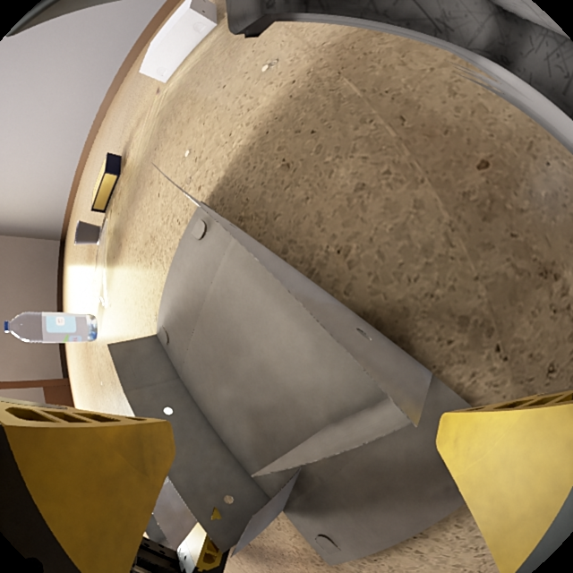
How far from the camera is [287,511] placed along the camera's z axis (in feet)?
0.599

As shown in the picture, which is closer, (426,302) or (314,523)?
(426,302)

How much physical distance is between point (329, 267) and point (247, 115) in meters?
0.199

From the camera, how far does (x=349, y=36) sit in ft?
0.528

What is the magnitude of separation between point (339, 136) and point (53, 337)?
834mm

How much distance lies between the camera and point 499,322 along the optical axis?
106mm

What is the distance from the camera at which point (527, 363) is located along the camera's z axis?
9.3 centimetres

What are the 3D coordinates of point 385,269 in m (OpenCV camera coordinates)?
(0.060, -0.011, 0.150)

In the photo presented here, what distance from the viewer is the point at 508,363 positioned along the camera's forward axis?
0.329 feet

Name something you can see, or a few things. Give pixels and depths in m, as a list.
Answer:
- clear water bottle [82, 329]: 0.596 m
- small box [99, 202]: 0.611 m
- grey cup [81, 236]: 0.601 m
- white box [175, 35]: 0.336 m

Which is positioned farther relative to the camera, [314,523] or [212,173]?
[212,173]

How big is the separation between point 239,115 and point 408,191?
0.710 feet

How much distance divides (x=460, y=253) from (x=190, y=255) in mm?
251

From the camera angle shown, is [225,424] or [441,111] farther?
[225,424]

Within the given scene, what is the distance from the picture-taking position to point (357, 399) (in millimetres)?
153

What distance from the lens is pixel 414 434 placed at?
12.5cm

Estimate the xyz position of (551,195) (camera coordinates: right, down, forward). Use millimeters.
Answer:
(147, -50, 83)

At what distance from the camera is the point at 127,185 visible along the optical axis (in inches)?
19.90
